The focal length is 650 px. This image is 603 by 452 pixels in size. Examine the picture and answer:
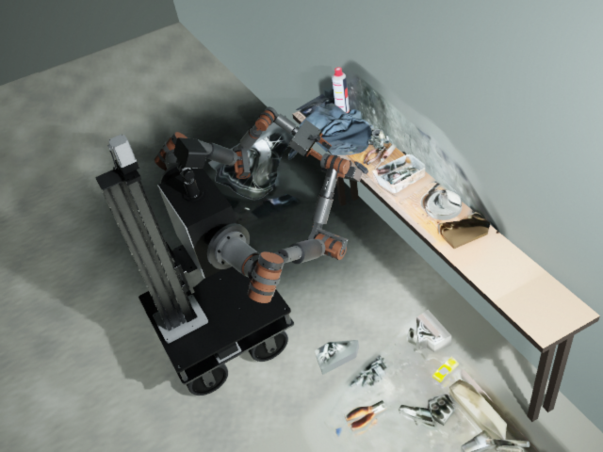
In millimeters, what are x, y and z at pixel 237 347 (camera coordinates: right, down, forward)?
(-263, 500, 2694)

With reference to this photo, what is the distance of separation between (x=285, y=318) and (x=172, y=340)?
47.2cm

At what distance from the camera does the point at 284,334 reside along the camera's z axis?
114.74 inches

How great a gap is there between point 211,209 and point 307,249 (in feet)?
1.213

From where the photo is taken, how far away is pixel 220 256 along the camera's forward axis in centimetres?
228.3

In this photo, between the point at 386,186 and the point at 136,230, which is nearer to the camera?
the point at 136,230

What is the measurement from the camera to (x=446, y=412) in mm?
2646

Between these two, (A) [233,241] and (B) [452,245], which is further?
(B) [452,245]

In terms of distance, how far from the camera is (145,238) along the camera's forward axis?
2.340 m

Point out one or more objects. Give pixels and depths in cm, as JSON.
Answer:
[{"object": "beige elongated block", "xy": [480, 417], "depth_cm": 259.8}, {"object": "round steel pulley", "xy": [442, 203], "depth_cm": 265.3}, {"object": "translucent plastic tub", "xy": [379, 177], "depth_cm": 280.6}, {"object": "orange handled pliers", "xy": [366, 411], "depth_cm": 272.0}]

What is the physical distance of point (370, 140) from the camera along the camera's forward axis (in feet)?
9.844

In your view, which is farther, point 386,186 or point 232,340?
point 386,186

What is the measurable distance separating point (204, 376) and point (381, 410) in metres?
0.755

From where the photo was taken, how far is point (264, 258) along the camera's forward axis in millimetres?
2136

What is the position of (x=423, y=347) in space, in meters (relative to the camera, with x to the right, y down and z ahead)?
(0.545, 0.545, 2.910)

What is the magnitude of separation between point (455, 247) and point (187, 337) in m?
1.134

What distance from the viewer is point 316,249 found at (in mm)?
2342

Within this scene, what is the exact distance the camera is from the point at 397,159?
2867 millimetres
